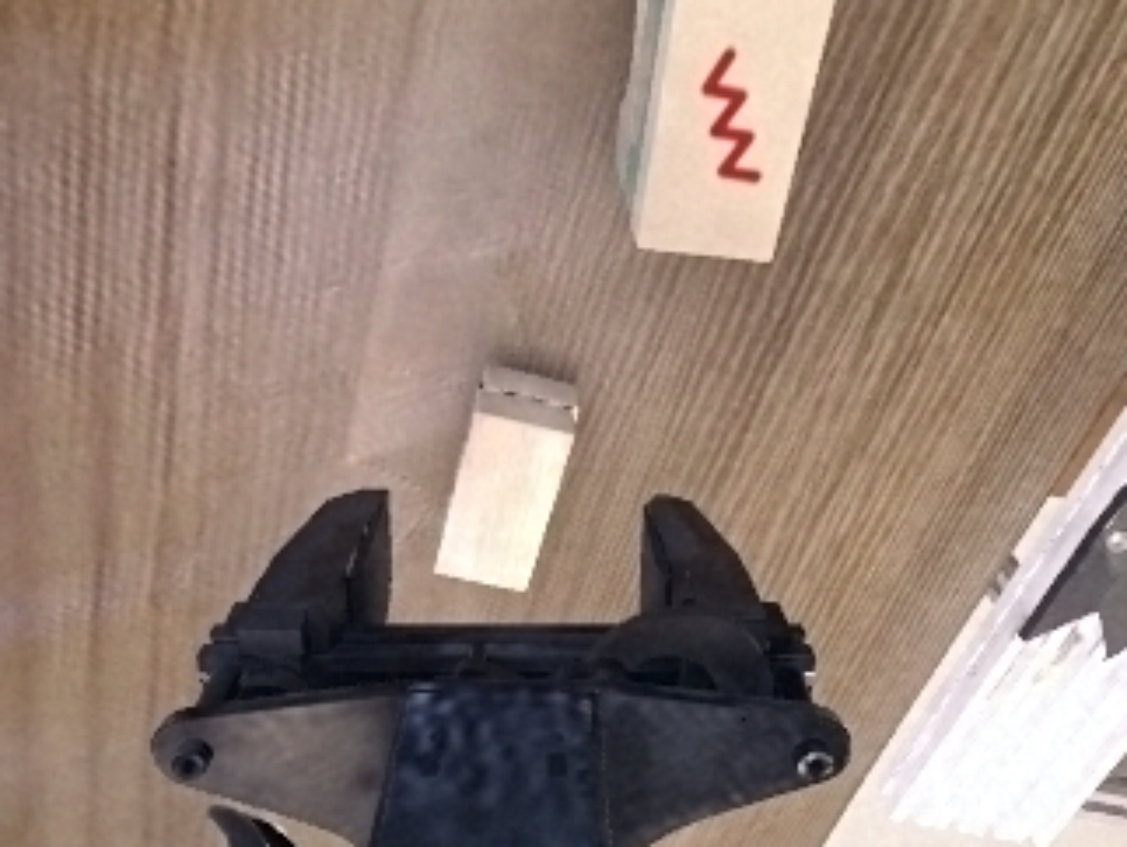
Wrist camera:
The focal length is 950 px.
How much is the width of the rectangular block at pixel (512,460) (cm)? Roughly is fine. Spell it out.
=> Three centimetres.
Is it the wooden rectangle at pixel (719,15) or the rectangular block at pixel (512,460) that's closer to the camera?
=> The wooden rectangle.
